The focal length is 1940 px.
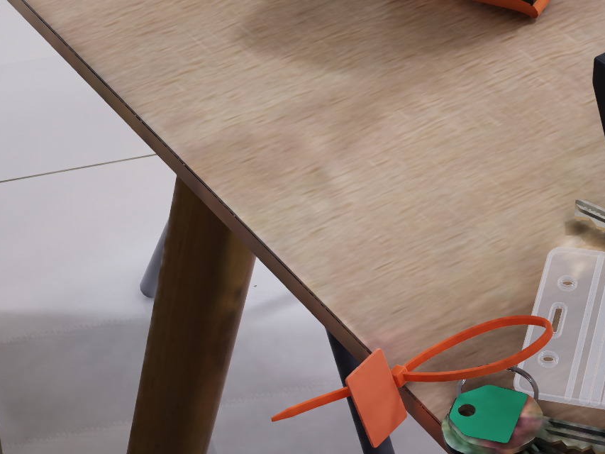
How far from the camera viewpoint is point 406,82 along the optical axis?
0.67m

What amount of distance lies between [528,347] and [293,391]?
1122 millimetres

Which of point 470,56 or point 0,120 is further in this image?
point 0,120

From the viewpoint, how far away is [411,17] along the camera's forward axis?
701 millimetres

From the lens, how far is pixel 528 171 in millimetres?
628

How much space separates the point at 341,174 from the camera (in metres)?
0.63

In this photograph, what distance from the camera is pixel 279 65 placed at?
68.1cm

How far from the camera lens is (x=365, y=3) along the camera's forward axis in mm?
710

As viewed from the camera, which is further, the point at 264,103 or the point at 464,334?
the point at 264,103

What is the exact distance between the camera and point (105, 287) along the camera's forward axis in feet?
5.79

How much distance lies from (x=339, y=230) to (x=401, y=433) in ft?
3.31

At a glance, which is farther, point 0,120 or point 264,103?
point 0,120

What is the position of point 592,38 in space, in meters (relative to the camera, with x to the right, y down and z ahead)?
(0.102, -0.066, 0.685)

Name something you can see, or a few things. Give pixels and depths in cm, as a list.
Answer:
- id badge (594, 333): 56.2 cm

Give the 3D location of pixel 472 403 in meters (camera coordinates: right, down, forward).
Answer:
(0.047, 0.049, 0.536)

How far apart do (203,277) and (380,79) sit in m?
0.33

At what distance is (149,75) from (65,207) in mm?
1191

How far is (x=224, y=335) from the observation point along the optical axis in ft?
3.34
